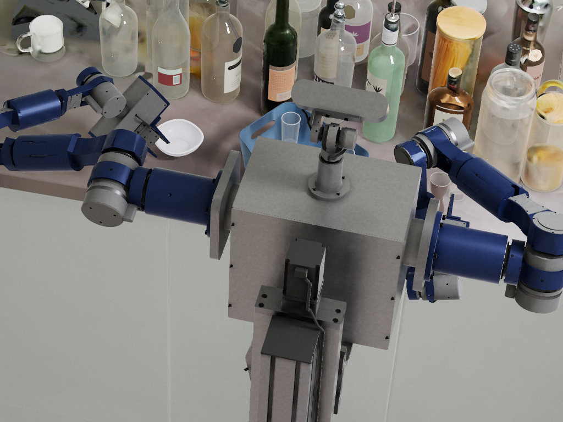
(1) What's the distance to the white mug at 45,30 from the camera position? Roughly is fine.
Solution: 3.6 meters
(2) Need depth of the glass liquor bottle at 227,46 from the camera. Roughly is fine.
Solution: 3.4 meters
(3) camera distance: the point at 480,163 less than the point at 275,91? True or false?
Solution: True
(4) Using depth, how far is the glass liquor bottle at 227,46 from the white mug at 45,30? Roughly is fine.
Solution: 0.4 meters
